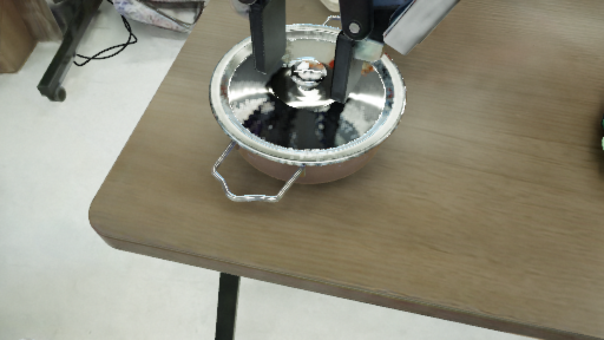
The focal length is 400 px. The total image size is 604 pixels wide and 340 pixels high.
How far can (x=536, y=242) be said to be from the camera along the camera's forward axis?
0.630ft

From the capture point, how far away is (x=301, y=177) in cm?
19.7

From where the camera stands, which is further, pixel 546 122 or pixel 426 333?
pixel 426 333

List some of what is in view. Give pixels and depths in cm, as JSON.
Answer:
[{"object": "pot", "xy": [342, 171], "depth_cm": 19.9}]

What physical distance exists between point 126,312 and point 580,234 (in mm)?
883

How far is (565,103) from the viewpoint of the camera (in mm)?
245

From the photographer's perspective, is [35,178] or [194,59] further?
[35,178]

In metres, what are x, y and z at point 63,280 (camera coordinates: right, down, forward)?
(-0.534, 0.246, 0.899)

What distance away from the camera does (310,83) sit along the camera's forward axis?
0.193 meters

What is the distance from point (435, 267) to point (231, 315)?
516mm

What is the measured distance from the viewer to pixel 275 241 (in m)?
0.189

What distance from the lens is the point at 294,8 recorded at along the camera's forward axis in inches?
11.53

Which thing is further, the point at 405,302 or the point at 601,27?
the point at 601,27

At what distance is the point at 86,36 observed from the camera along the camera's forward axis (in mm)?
1389

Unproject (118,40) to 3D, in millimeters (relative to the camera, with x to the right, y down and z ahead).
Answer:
(-628, -442, 1378)

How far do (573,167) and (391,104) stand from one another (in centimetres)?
10.9

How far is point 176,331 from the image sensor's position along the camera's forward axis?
841mm

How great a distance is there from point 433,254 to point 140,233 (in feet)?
0.451
